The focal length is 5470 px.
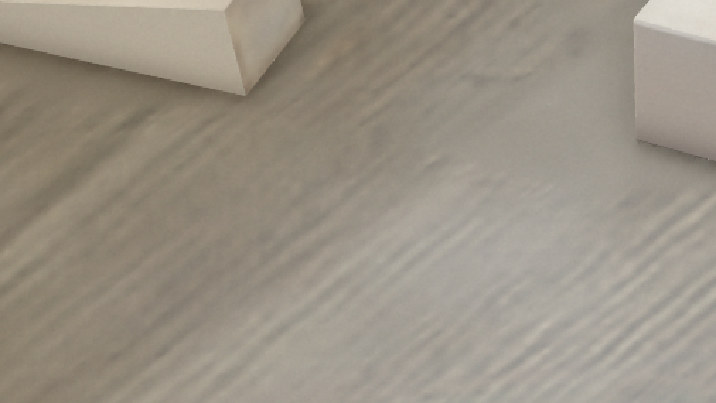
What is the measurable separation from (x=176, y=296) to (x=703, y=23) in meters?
0.113

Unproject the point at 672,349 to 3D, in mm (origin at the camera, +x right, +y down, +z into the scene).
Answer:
(58, 27, 1009)

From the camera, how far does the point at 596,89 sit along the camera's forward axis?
3.535 ft

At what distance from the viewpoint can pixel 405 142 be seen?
106.6cm

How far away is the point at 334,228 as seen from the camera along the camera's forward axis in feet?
3.428

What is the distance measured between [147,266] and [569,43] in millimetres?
107

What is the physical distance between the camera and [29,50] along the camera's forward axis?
3.606 ft

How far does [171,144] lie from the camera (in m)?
1.070

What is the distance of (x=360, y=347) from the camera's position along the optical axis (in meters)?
1.014

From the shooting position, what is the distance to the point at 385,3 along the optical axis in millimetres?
1106

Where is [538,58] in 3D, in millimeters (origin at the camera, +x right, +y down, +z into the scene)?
(36, -28, 1087)

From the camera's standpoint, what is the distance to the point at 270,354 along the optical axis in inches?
39.92

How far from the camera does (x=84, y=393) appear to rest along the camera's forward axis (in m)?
1.007

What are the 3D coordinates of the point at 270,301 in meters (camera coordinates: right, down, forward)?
(-0.016, 0.019, 1.027)

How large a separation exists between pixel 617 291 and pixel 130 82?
0.396 feet
